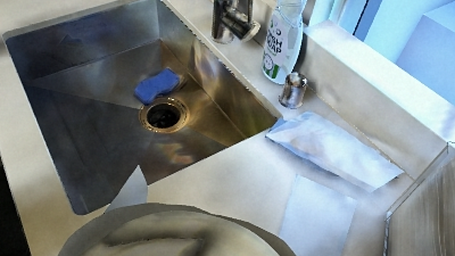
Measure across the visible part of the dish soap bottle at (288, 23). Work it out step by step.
True size ≈ 6.1 cm
Opposite edges: (270, 20), (302, 26)
Apparent size = √((302 - 270)² + (26 - 20)²) = 33 px
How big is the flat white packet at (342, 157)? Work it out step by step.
True size ≈ 21.4 cm
Opposite edges: (278, 118), (385, 184)
Apparent size = √((385 - 278)² + (184 - 118)²) = 126 px
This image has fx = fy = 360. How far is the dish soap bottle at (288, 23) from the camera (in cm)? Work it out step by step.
Distance = focal length × true size / apparent size = 360 × 6.1 / 33 = 66.5 cm
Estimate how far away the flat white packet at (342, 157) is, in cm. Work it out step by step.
Distance = focal length × true size / apparent size = 360 × 21.4 / 126 = 61.1 cm
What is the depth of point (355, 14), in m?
0.72
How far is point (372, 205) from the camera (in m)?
0.58
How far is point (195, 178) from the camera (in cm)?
61.0
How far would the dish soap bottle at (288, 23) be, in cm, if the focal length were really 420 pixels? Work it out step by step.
Distance = focal length × true size / apparent size = 420 × 6.1 / 33 = 77.6 cm
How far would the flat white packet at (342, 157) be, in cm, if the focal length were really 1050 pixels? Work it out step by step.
Distance = focal length × true size / apparent size = 1050 × 21.4 / 126 = 178.3 cm
